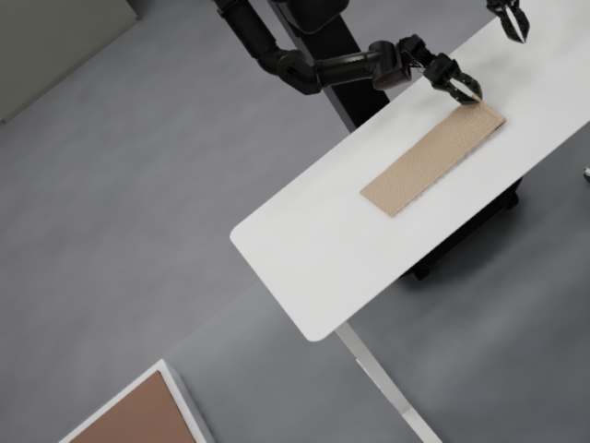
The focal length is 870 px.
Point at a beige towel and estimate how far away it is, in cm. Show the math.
Position in the image: (404, 170)
Edges: (375, 204), (490, 106)
Size in the image = √((490 - 375)² + (204 - 106)²) = 151 px
Physical size ≈ 39.0 cm
Distance from the camera = focal length · physical size / size in the image = 870 · 39.0 / 151 = 224.7 cm
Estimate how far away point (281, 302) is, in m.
2.19
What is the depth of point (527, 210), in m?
3.08
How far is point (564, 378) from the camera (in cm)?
256.1
